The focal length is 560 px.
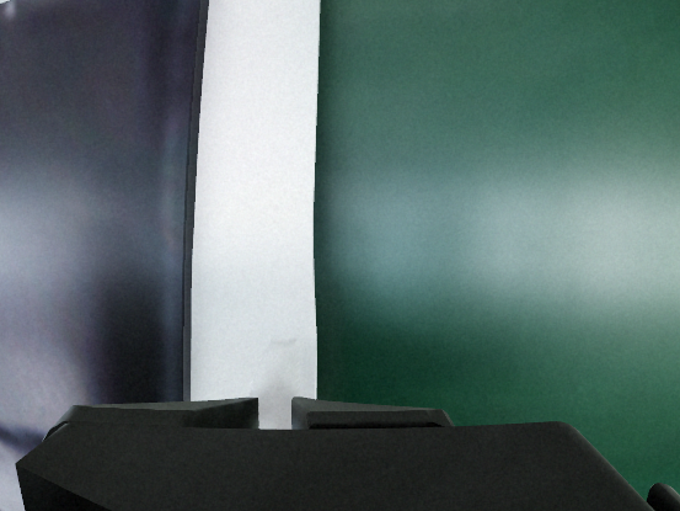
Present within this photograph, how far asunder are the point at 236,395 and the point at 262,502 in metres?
0.10

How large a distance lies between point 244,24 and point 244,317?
0.246 ft

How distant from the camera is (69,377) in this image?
167mm

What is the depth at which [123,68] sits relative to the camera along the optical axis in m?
0.14

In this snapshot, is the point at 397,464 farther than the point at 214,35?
No

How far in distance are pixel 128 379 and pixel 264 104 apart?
91mm

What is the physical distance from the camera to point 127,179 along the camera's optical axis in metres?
0.14

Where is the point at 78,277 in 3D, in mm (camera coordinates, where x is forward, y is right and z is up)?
(155, -78, -6)

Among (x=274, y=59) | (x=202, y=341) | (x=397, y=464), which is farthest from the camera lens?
(x=202, y=341)

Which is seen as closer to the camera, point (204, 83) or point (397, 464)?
point (397, 464)

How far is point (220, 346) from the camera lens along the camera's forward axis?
5.94 inches

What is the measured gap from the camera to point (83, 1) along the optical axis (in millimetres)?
133

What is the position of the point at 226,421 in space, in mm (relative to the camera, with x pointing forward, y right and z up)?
(89, -19, -28)

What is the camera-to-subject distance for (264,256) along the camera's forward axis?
140mm

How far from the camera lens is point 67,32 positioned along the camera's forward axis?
0.449 ft

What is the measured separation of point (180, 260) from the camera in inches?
5.64

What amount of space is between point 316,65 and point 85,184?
73 mm
